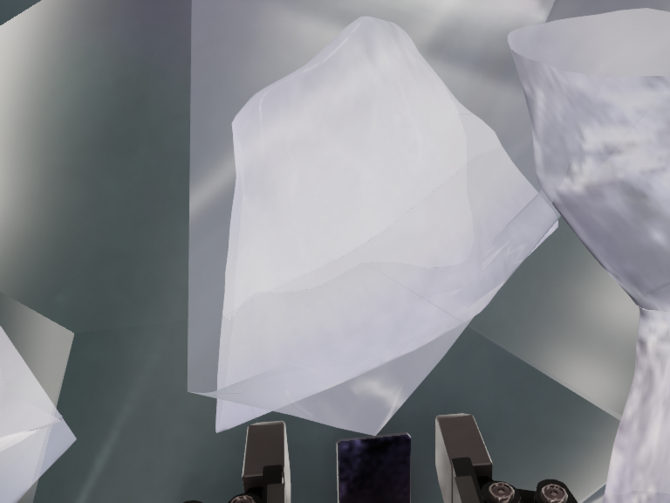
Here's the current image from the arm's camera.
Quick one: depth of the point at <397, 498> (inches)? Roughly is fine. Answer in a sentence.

From the lens, the point at <397, 498> is about 7 in away.

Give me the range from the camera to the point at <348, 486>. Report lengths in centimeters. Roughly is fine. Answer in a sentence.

In camera coordinates, the point at <348, 486> has a depth of 18 cm.

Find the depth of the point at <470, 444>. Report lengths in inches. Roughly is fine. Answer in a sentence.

The distance between the lens and the point at <470, 444> is 7 in.

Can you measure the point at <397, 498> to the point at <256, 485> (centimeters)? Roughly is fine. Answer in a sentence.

distance from the point at <397, 498> to the point at <256, 485> is roughly 4 cm

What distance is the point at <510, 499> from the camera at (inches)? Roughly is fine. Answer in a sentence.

The camera sees the point at <510, 499> at a depth of 6 in.

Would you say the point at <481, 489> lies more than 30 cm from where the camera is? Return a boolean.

false

